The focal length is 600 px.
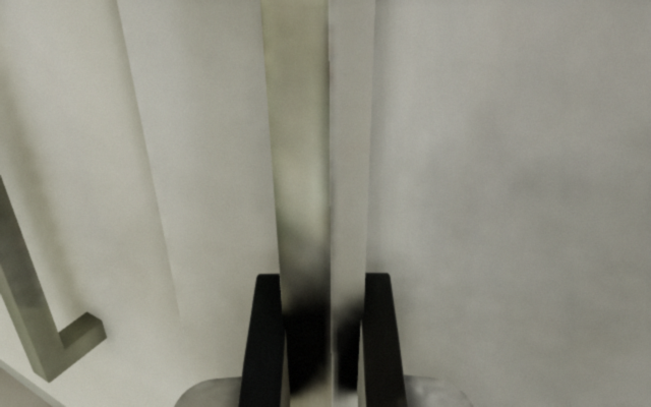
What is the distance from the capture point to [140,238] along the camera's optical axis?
0.735 ft

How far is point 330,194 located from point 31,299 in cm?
19.9

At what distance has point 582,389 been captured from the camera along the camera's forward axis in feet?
0.40

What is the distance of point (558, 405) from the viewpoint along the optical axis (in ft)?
0.42

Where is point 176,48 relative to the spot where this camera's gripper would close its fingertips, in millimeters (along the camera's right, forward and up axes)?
(-35, 9, 60)

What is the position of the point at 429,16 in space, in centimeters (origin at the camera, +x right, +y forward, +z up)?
(1.8, 10.2, 3.2)

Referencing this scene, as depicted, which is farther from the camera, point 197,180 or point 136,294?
point 136,294

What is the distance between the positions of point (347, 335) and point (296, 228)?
0.03 meters

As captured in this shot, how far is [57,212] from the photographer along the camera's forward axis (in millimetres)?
253

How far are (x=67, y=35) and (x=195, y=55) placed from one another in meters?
0.07

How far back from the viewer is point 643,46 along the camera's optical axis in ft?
0.28

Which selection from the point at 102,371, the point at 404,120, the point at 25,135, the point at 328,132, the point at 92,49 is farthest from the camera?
the point at 102,371

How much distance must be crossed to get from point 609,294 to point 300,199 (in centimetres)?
6.0

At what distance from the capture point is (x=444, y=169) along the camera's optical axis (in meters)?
0.12

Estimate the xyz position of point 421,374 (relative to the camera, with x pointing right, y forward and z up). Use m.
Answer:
(0.024, 0.149, -0.043)

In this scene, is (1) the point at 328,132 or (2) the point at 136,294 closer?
(1) the point at 328,132

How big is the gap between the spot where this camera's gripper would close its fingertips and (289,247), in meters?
0.04

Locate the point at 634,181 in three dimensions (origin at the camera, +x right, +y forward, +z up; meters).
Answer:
(0.049, 0.096, 0.004)

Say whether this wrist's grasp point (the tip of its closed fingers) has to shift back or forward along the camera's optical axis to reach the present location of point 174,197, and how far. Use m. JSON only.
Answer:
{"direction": "forward", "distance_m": 0.041}

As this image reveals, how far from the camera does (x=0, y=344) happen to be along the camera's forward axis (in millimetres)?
395

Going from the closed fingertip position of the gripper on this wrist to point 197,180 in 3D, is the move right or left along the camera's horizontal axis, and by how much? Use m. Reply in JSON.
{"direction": "left", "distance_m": 0.035}

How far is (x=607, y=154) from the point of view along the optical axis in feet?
0.32

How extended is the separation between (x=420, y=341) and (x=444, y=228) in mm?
35

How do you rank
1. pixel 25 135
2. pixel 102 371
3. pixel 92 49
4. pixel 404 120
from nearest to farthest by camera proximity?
pixel 404 120 → pixel 92 49 → pixel 25 135 → pixel 102 371

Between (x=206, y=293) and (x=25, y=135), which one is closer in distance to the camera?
(x=206, y=293)

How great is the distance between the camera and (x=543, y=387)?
0.419ft
